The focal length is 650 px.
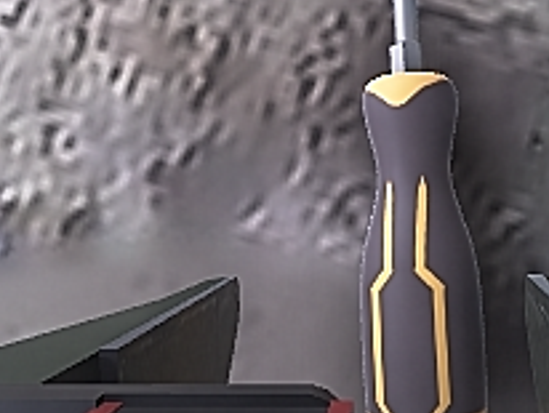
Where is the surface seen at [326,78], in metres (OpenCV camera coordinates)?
(0.016, -0.038, 0.188)

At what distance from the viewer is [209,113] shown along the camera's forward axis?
0.198 m

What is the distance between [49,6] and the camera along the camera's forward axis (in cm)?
21.4

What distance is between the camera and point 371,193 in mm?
184

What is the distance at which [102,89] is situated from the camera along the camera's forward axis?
20.8 cm

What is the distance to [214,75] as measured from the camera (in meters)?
0.198

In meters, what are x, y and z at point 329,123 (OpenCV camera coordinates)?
(0.017, -0.024, 0.188)

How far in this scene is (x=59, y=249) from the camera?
212 millimetres

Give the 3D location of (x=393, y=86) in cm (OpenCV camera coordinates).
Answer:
(3.0, -3.0, 15.7)

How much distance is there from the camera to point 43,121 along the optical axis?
0.701ft

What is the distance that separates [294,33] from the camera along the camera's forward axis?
191mm

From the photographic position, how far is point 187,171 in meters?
0.200
